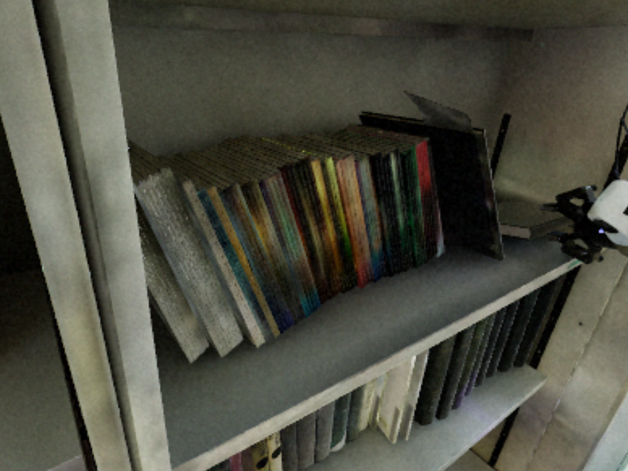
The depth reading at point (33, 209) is 14.5 centimetres.
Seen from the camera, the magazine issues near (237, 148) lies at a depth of 49.8 centimetres.
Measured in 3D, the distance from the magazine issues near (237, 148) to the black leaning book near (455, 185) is 36.5 centimetres.
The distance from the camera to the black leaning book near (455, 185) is 66.2 centimetres.
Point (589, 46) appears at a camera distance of 85.4 centimetres.
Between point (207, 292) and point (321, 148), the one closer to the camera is point (207, 292).
